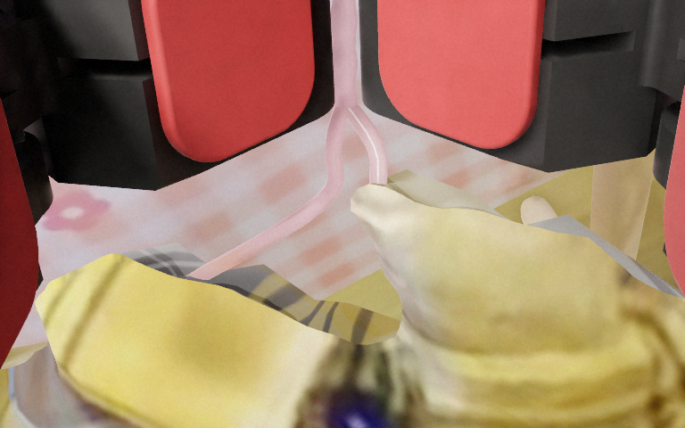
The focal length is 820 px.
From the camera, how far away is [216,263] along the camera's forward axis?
0.175 m

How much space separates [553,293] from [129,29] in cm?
8.5

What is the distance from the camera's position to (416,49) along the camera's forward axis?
127 millimetres

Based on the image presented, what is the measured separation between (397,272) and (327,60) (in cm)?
4.2

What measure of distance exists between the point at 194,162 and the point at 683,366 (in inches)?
3.75

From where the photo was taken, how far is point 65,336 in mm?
178

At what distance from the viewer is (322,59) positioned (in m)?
0.139

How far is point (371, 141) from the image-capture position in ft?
0.506

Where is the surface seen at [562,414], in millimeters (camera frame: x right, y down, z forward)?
(42, 38, 155)

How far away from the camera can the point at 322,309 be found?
19.0 cm

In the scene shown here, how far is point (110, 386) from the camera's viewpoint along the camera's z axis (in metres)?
0.181

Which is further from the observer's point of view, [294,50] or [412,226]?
[412,226]

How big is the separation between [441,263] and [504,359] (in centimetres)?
2.2

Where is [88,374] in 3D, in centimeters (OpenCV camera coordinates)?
(-5.6, 3.5, 18.0)

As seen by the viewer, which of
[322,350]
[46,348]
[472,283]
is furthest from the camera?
[46,348]

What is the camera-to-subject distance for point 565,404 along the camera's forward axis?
0.506ft

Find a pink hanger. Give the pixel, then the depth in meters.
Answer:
(338, 127), 0.156 meters

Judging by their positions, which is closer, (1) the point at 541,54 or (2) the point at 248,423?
(1) the point at 541,54
